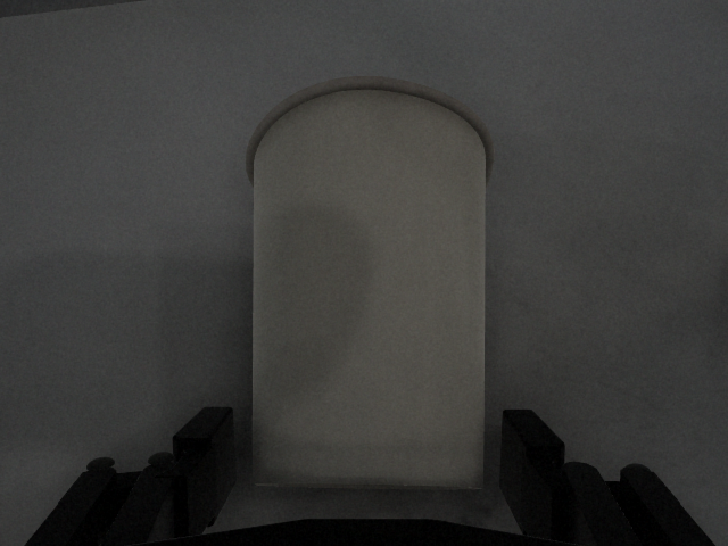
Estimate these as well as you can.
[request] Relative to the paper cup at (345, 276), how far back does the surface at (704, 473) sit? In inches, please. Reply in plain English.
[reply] Around 1.9 inches, I think.
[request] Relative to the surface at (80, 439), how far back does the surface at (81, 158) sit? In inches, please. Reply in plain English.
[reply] Around 1.9 inches, I think.
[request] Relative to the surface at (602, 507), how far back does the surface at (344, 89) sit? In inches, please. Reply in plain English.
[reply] Around 1.4 inches, I think.
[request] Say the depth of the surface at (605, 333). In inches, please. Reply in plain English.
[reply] Maybe 6.7 inches.
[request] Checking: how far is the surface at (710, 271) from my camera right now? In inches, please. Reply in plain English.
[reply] About 7.5 inches.
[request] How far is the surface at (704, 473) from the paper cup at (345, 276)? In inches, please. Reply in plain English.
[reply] Around 5.1 inches.
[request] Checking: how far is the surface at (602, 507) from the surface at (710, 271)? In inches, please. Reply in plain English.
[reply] 5.9 inches
